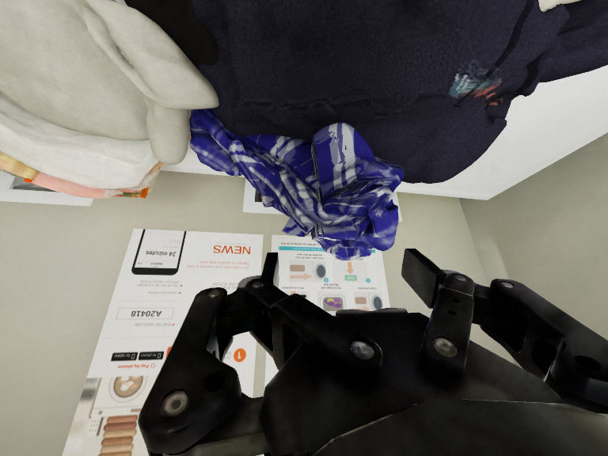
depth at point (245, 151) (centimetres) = 33.0
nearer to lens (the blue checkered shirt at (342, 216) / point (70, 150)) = blue checkered shirt at (342, 216)
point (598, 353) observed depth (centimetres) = 7.1
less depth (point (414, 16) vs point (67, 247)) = point (414, 16)
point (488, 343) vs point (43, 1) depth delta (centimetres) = 52.2
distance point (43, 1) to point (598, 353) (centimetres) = 51.6
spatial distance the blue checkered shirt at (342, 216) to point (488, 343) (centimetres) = 84.6
